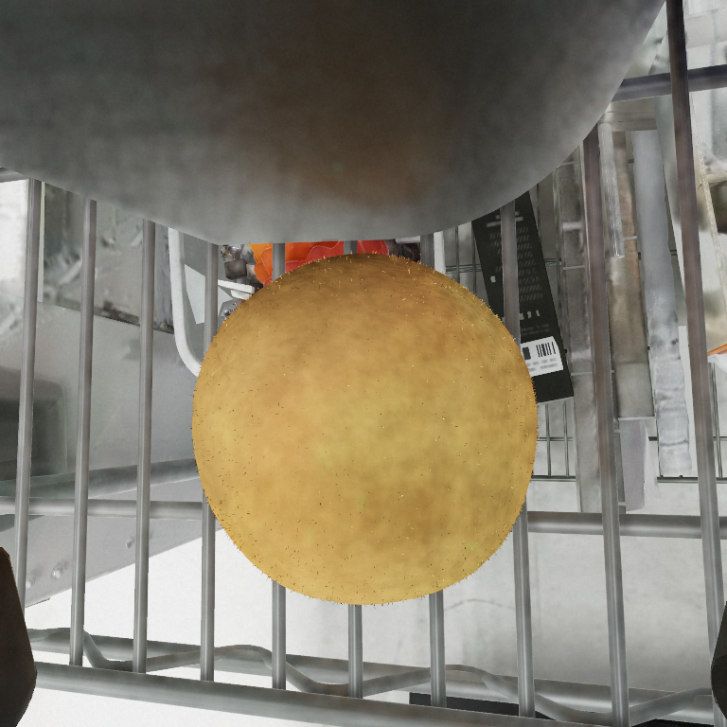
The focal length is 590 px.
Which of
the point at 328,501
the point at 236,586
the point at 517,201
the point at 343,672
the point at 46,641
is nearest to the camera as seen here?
the point at 328,501

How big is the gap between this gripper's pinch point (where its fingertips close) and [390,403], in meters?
0.020

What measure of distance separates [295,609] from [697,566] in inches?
22.25

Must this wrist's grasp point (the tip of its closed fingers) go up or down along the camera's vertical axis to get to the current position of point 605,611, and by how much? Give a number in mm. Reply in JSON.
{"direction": "down", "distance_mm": 310}

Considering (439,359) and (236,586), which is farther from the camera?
(236,586)

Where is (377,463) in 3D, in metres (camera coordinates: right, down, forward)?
(0.002, 0.014, 0.080)

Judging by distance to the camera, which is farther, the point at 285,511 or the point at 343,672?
the point at 343,672

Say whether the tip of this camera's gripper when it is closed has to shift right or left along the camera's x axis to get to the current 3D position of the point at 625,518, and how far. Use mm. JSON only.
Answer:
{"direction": "right", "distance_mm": 58}

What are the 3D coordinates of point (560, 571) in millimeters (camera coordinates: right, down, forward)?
(272, 286, 812)

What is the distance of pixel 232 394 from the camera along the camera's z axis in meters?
0.088

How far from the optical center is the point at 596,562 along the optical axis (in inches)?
31.57

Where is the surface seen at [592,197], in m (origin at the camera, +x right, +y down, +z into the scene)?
(0.054, -0.039, 0.138)

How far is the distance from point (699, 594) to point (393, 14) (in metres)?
0.901

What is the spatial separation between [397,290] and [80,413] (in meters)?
0.118

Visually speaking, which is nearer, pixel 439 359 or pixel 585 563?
pixel 439 359

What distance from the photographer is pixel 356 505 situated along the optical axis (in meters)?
0.081

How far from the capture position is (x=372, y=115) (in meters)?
0.073

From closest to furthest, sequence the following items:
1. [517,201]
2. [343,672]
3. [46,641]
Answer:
[343,672] < [46,641] < [517,201]

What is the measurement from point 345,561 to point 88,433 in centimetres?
11.3

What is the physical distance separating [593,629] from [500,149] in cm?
85.2

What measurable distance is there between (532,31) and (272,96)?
30 mm

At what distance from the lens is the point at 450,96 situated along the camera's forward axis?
0.072 m

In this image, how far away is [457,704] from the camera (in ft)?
2.402

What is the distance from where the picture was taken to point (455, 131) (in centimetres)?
8.3

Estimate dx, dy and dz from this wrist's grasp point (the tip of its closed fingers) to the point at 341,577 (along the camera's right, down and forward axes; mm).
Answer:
(-5, 7, 12)

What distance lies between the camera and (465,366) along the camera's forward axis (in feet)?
0.285

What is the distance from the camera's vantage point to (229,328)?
3.81 inches
